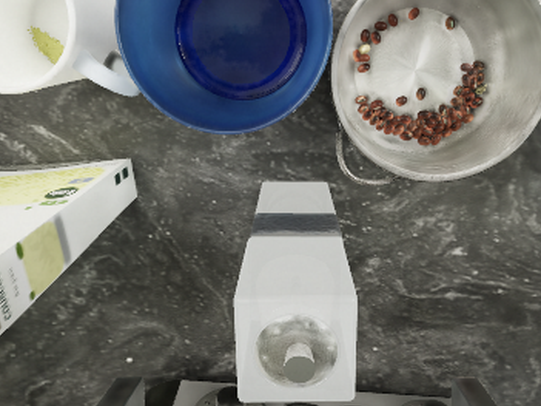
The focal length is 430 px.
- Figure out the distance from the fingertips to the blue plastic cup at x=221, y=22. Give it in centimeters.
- The separation between the fingertips and the blue plastic cup at x=221, y=22 measures 16.9 cm.
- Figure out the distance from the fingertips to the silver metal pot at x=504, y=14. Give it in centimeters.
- The separation between the fingertips and the silver metal pot at x=504, y=14 measures 23.2 cm.
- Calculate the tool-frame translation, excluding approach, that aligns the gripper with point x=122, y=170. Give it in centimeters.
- Aligning the claw with point x=122, y=170 in the gripper's own frame takes 11.5 cm left and 5.2 cm up.
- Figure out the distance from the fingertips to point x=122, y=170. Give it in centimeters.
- The separation between the fingertips and point x=122, y=170 measures 20.0 cm.
